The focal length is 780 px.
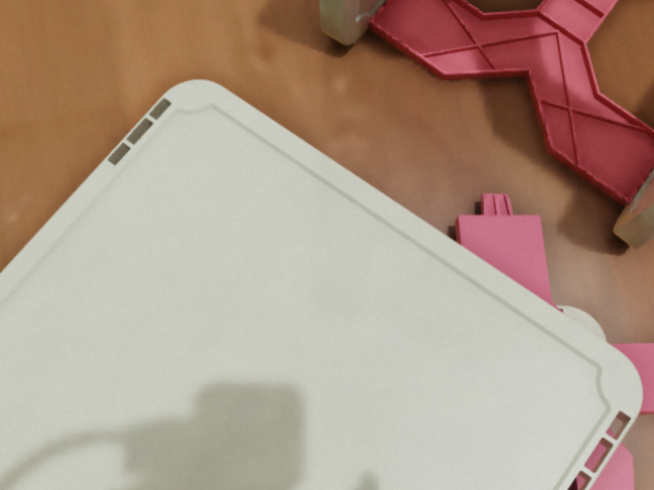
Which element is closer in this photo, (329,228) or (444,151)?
(329,228)

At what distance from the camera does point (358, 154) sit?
40.3 centimetres

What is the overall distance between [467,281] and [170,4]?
0.717 ft

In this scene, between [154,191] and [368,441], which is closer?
[368,441]

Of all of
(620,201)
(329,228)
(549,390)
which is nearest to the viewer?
(549,390)

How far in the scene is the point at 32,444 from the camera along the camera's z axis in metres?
0.343

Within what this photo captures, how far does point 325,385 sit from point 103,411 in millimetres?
98

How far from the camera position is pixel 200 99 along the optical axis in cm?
39.2

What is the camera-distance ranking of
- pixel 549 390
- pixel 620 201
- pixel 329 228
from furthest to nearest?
pixel 620 201
pixel 329 228
pixel 549 390

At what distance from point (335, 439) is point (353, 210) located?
4.11 inches

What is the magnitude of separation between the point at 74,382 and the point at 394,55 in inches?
8.96

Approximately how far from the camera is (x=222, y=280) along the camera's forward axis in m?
0.359

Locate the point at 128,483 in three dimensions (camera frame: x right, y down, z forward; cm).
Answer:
(-8.3, 10.1, 33.2)

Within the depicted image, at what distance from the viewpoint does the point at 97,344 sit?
0.355 meters

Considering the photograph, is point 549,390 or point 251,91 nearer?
point 549,390

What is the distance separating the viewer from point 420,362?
334mm

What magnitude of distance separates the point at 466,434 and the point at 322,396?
0.063 metres

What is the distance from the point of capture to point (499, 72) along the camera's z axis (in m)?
0.404

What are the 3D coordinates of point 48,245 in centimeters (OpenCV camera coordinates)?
(-12.9, 0.0, 37.4)

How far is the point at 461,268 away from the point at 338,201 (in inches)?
2.58

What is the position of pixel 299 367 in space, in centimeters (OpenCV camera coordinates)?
(-1.2, 5.4, 34.0)

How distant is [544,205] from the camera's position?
0.395 m

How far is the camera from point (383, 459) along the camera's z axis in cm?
32.2
